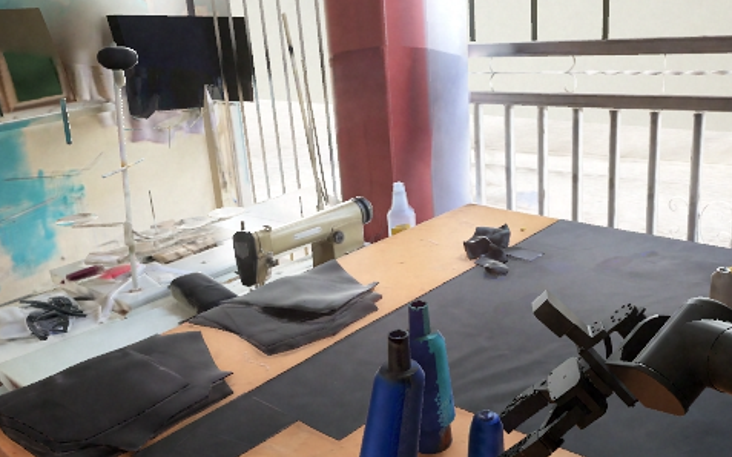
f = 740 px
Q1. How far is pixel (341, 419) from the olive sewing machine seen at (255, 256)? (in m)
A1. 0.81

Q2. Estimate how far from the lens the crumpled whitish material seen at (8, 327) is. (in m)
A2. 2.06

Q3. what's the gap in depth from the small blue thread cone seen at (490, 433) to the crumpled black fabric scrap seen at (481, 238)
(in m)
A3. 0.91

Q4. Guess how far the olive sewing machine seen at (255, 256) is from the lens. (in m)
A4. 1.94

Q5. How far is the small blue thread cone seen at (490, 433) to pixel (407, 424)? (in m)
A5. 0.11

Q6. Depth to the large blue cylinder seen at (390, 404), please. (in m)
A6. 0.95

